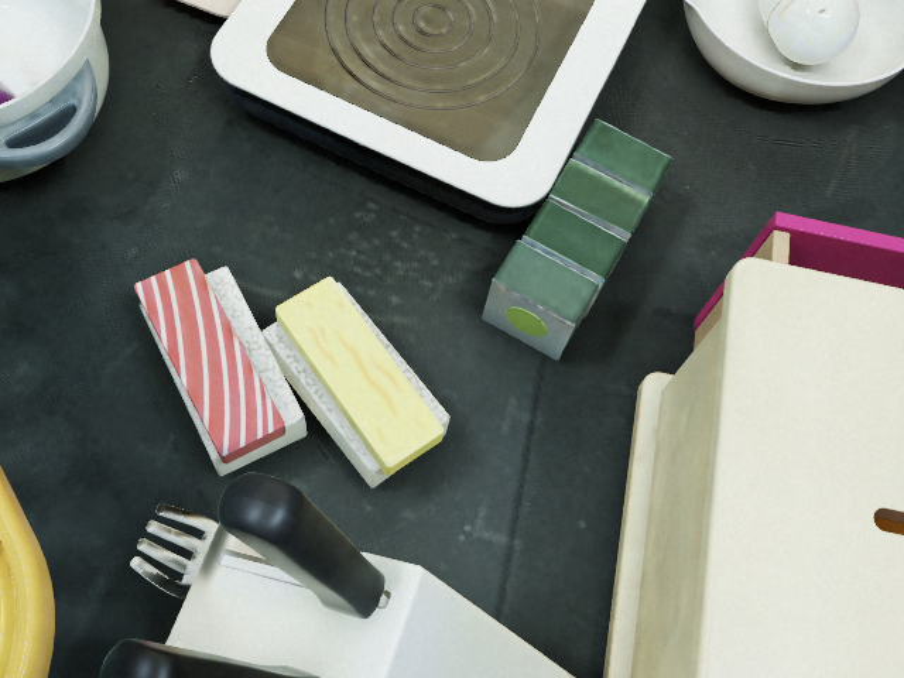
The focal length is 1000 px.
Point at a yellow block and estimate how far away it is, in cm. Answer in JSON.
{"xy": [372, 397], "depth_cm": 35.7}
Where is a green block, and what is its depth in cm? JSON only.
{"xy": [536, 312], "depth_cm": 38.2}
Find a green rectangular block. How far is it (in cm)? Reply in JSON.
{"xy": [606, 197], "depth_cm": 39.7}
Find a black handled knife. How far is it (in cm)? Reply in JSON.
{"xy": [288, 523], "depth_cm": 19.5}
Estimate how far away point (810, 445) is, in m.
0.284
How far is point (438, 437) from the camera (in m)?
0.355
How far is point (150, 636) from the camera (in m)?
0.351
